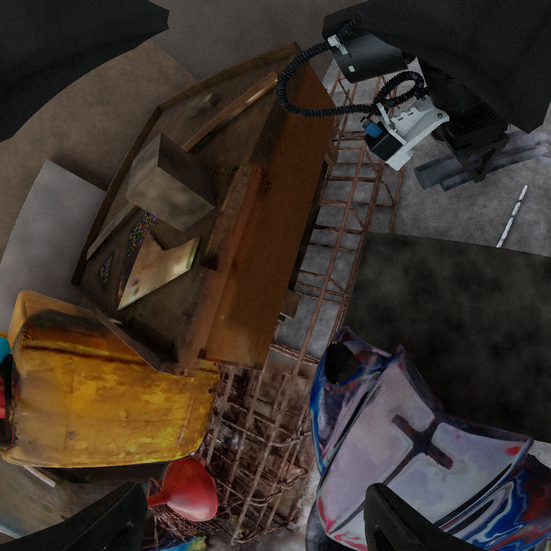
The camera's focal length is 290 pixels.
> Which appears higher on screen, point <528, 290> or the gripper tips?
point <528, 290>
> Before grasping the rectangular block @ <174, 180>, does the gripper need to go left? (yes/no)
yes
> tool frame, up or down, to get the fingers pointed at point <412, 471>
down
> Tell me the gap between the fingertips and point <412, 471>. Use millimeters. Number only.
222
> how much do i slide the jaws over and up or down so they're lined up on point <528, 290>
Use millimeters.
right: 376 / up: 29
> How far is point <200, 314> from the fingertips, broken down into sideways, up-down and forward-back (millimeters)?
left: 56 / up: 11 / forward: 189
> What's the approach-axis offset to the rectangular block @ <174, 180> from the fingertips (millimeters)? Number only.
208
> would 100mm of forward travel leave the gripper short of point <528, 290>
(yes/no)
yes
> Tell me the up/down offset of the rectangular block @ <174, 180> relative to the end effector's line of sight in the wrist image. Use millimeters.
up: 136
